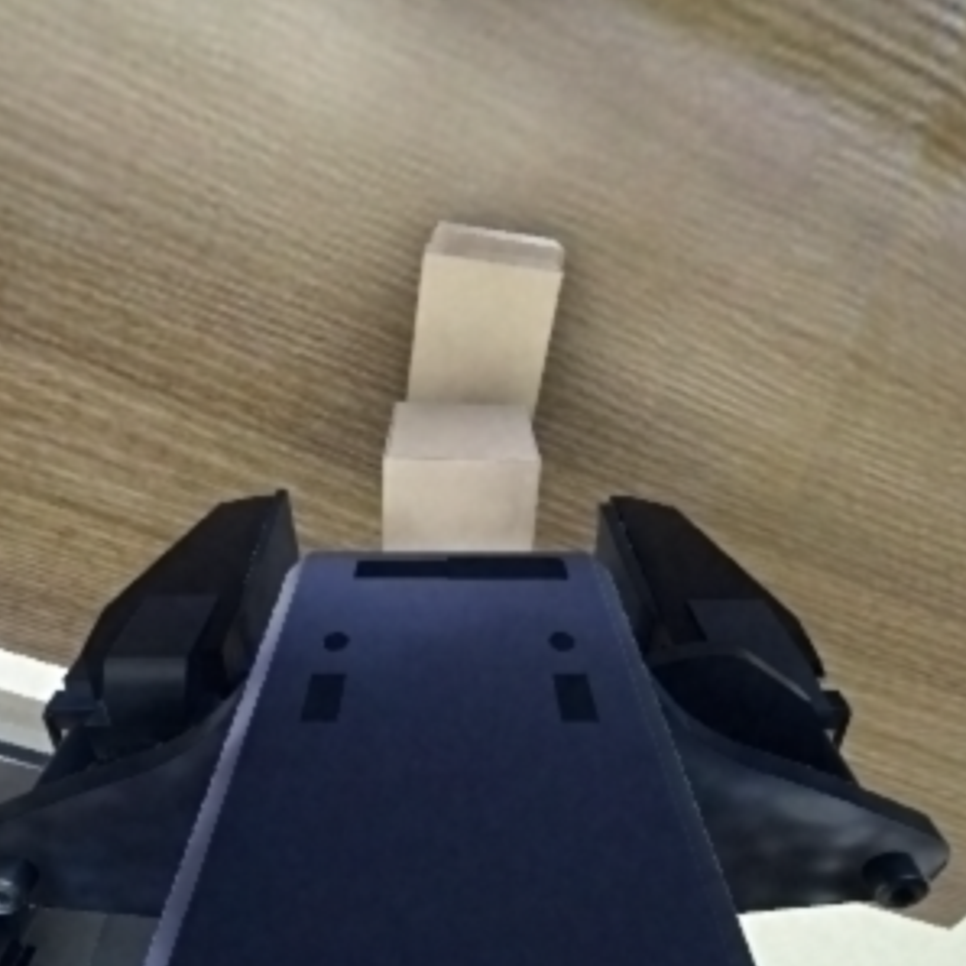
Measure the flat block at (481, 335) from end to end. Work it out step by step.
Real size ≈ 3.3 cm
Edge pixels: (471, 404), (494, 253)
Size in pixels = √((494 − 471)² + (404 − 253)²) = 153 px
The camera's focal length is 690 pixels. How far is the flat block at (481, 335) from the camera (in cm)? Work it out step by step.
Distance from the camera = focal length × real size / size in pixels = 690 × 3.3 / 153 = 14.9 cm
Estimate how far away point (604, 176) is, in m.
0.163
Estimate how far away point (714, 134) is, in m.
0.159
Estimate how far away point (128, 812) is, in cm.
6.8
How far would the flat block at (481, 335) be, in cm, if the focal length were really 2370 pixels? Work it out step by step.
Distance from the camera = focal length × real size / size in pixels = 2370 × 3.3 / 153 = 51.1 cm
